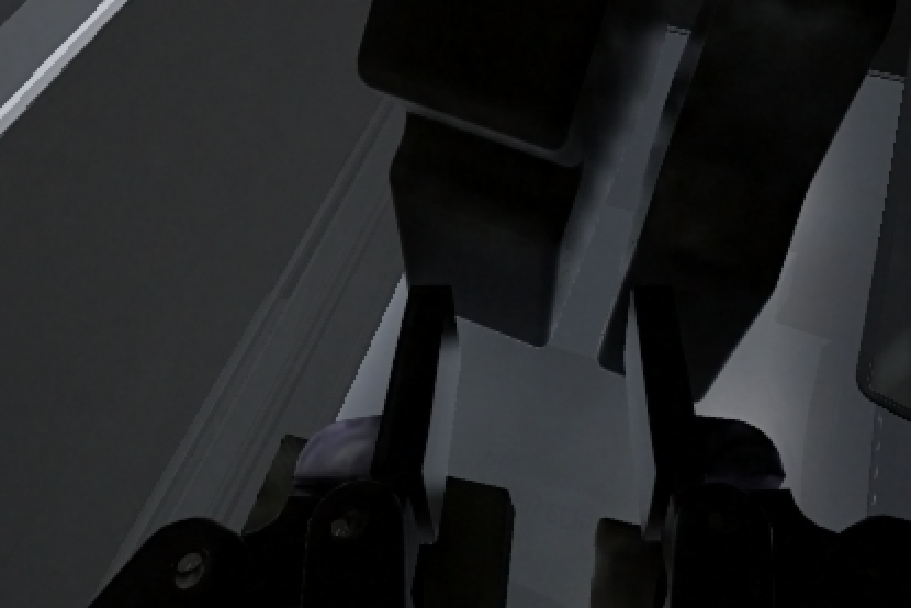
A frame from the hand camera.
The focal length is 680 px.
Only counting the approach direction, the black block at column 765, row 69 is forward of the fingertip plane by 1 in.
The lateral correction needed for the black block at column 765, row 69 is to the right.
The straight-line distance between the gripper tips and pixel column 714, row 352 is 2 in.
